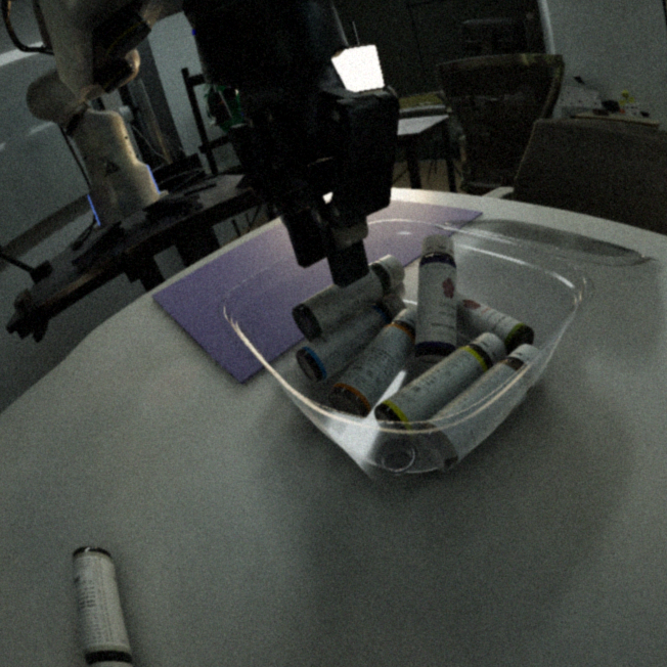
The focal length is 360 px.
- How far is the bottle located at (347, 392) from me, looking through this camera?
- The distance between the lens and the bottle located at (347, 392) is 177 mm.
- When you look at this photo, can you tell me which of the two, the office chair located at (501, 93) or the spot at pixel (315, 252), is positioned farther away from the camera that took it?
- From the camera's viewpoint, the farther of the office chair located at (501, 93) and the spot at pixel (315, 252) is the office chair located at (501, 93).
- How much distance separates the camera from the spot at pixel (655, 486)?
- From the viewpoint of this photo, the spot at pixel (655, 486) is 109 mm away.
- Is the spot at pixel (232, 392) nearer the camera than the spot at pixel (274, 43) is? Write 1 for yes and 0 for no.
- 0
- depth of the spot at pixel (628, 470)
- The depth of the spot at pixel (628, 470) is 121 mm.
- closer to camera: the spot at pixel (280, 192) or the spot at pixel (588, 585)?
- In this photo, of the spot at pixel (280, 192) and the spot at pixel (588, 585), the one closer to the camera is the spot at pixel (588, 585).
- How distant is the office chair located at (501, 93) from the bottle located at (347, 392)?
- The vector from the bottle located at (347, 392) to the office chair located at (501, 93) has a length of 1401 mm.
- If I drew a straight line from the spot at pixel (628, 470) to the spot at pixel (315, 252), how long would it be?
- The segment joining the spot at pixel (628, 470) and the spot at pixel (315, 252) has a length of 221 mm.
